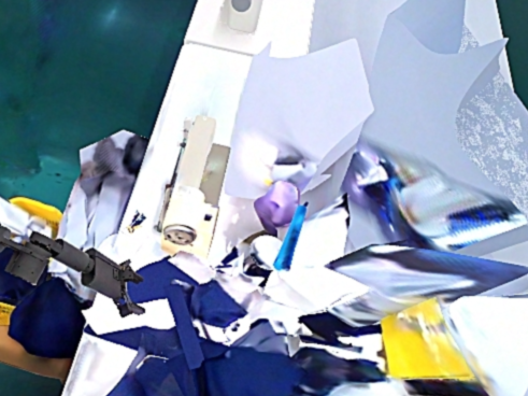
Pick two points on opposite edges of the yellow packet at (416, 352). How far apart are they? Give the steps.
True size ≈ 19.4 cm
Edge pixels: (388, 364), (452, 338)
Size in the image = √((452 − 388)² + (364 − 338)²) = 69 px
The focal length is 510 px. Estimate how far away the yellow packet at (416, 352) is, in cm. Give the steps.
Depth = focal length × true size / size in the image = 510 × 19.4 / 69 = 143.4 cm
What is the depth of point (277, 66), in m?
2.046
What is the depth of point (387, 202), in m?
1.728
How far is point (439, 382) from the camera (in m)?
1.477
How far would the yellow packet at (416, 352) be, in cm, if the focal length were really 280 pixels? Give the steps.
Depth = focal length × true size / size in the image = 280 × 19.4 / 69 = 78.7 cm
